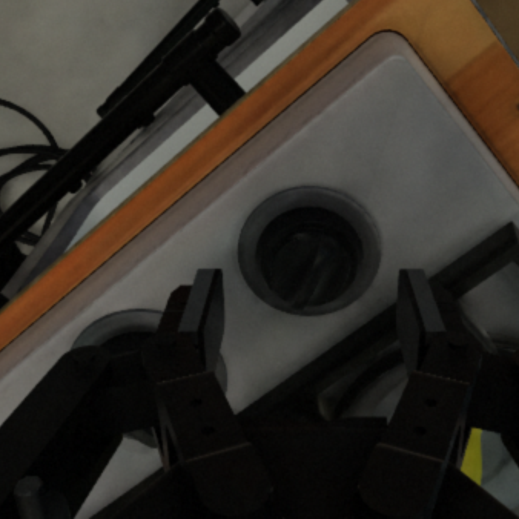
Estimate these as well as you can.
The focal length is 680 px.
The stove knob at pixel column 289, row 247 is approximately 0.034m in width.
Measured from the camera, the stove knob at pixel column 289, row 247 is 0.218m away.
